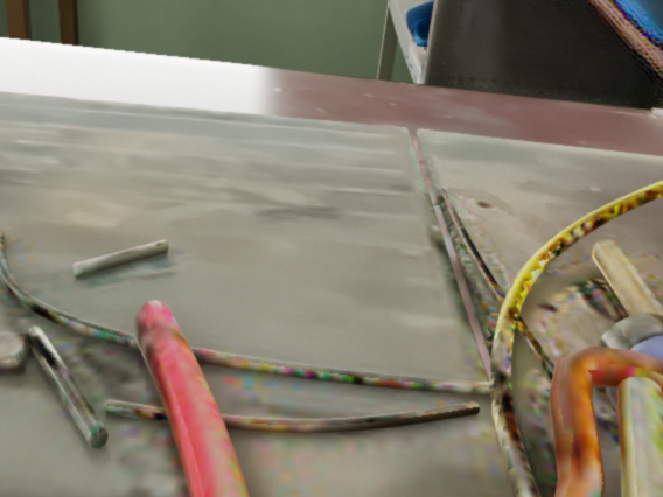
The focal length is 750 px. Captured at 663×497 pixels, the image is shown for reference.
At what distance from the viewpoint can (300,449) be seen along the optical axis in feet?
0.48

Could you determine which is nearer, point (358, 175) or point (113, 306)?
point (113, 306)

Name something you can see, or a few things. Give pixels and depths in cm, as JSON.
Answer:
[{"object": "bent orange-red tube", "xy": [569, 408], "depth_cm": 11.4}, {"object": "wire", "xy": [434, 384], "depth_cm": 16.6}]

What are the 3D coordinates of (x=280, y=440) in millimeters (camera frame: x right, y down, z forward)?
(-10, 38, 148)

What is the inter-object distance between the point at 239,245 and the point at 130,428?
0.272ft

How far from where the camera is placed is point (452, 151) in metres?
0.32

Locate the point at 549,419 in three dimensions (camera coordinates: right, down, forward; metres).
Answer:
(0.047, 0.037, 0.164)

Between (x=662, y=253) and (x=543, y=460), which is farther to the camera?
(x=662, y=253)

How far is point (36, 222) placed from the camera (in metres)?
0.22

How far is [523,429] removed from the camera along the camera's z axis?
0.526 ft

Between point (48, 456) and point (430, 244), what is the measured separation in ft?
0.44

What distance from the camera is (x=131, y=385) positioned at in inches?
6.23

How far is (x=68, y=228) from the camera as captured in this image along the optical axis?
0.22 metres

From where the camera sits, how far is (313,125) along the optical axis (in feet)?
1.07

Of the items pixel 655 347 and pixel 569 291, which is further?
pixel 569 291

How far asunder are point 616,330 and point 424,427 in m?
0.05

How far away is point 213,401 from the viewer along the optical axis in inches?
5.48

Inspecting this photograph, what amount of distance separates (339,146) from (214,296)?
13.0 cm
